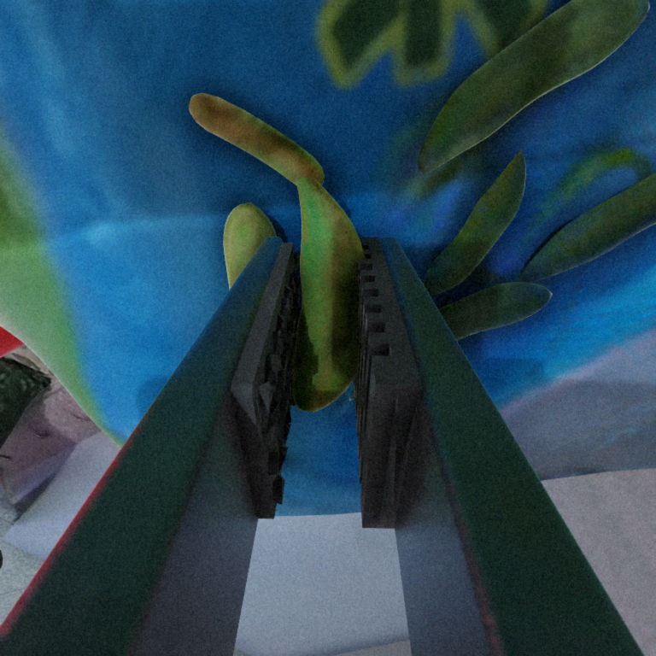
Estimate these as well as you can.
In three-dimensional space, how far apart are the bean pod at (325, 308) and the bean pods at (547, 53)?

It comes to 62 mm.

How far off is the bean pods at (547, 53) from whoever took this picture?

The bean pods at (547, 53) sits about 64 mm away.

How far from the camera would you say point (483, 286) is?

87 mm.

